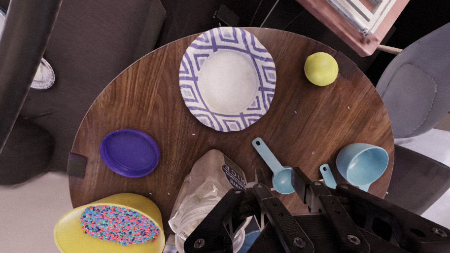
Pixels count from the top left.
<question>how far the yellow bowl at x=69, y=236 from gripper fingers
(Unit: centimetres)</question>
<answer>39.4</answer>
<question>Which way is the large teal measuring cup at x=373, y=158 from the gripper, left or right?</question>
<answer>right</answer>
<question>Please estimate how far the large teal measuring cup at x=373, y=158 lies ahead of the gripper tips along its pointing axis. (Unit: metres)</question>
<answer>0.158</answer>
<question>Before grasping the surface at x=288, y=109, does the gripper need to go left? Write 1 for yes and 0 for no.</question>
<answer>0</answer>
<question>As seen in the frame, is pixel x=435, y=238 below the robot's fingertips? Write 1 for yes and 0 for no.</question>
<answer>1</answer>
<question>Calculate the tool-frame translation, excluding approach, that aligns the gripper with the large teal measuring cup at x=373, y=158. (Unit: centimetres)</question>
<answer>right: 25.5 and down: 4.1</answer>
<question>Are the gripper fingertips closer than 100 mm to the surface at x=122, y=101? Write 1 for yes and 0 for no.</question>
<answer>0</answer>
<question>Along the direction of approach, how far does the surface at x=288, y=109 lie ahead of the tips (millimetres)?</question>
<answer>151</answer>
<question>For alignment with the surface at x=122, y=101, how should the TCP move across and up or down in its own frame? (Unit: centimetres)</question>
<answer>left: 23.7 and up: 8.1</answer>
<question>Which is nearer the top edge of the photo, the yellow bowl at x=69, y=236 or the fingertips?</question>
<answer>the fingertips</answer>
